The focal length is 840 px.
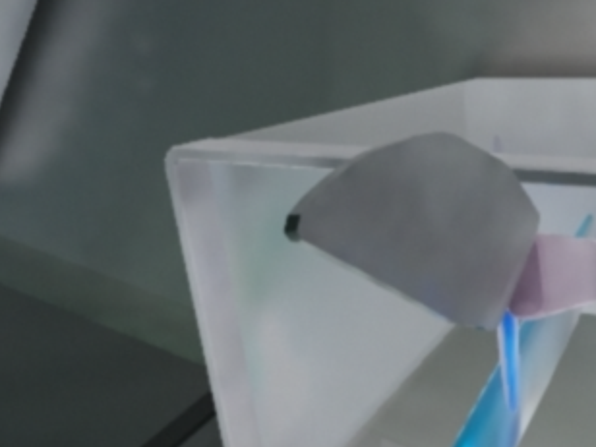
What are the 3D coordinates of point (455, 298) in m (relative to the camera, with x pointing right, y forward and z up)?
(0.020, 0.103, -0.009)

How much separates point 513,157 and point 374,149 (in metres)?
0.062

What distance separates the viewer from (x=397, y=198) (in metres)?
0.074

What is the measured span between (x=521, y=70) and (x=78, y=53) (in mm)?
173

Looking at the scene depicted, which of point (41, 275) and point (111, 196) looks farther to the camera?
point (41, 275)

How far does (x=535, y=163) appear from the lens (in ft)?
0.385

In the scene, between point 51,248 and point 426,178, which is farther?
point 51,248

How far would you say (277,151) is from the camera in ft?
0.464

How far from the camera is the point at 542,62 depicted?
0.742ft

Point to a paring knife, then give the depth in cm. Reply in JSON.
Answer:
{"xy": [447, 240], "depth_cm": 9.1}

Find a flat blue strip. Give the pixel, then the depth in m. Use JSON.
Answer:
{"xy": [507, 366], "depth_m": 0.135}

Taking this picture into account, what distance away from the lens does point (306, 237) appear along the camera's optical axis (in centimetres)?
6.2

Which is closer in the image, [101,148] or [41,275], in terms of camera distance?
[101,148]

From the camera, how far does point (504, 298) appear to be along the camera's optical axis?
0.128 m

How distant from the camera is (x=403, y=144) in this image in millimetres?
70

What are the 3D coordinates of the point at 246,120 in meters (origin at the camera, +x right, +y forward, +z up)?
(-0.016, 0.294, 0.035)

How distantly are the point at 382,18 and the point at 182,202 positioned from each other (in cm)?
11.7

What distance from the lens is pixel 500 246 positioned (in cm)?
11.3

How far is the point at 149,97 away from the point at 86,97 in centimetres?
3.2
